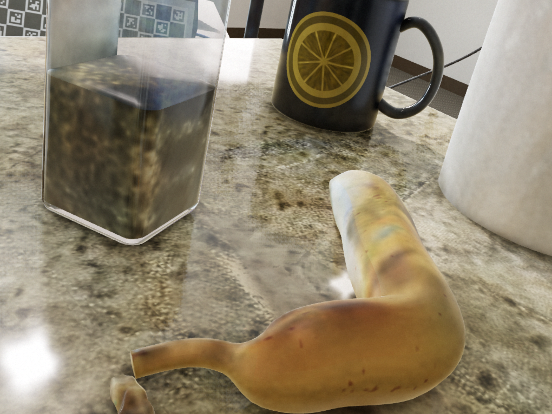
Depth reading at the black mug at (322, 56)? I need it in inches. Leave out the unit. 16.3
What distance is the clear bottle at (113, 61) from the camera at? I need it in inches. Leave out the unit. 8.9
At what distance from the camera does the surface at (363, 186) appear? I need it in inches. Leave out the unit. 11.3
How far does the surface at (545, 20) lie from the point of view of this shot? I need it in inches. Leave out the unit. 11.7
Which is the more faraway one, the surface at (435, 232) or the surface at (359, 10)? surface at (359, 10)
